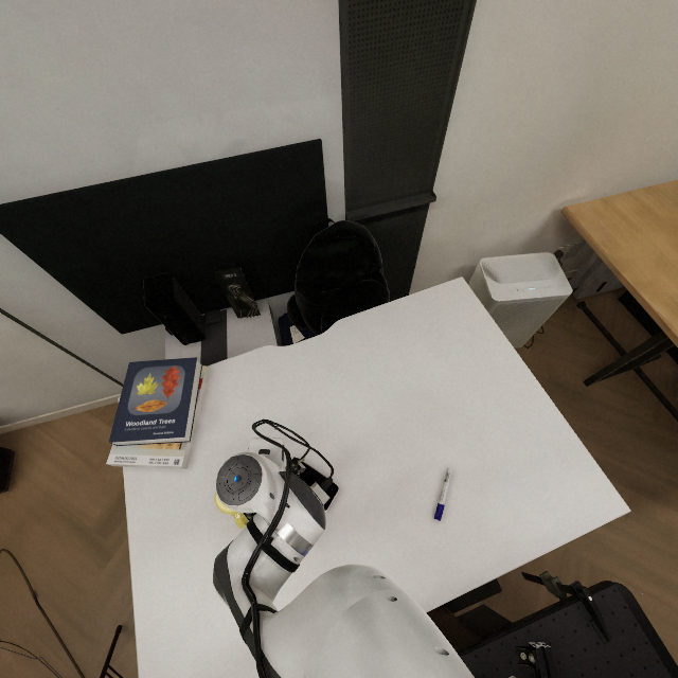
(1) Please give distance of the tall black box at [176, 308] from the white book at [123, 458]. (in cm) No need to be exact.
Solution: 47 cm.
(2) Depth to the white book at [123, 458], please. (in cm) No need to be exact.
Solution: 93 cm.
(3) Along the viewing direction, how far away is the tall black box at [176, 308]? (in cm) No need to be exact.
Solution: 113 cm.
(4) whats closer to the camera the spot at [571, 657] or the spot at [256, 149]
Solution: The spot at [571, 657].
(5) Taking depth into account, what's the distance between the spot at [643, 146] and the spot at [436, 493]? (in cm) No need to be exact.
Solution: 153 cm.
(6) Between the spot at [643, 146] and the spot at [436, 493], which is nearer the lens?
Solution: The spot at [436, 493].
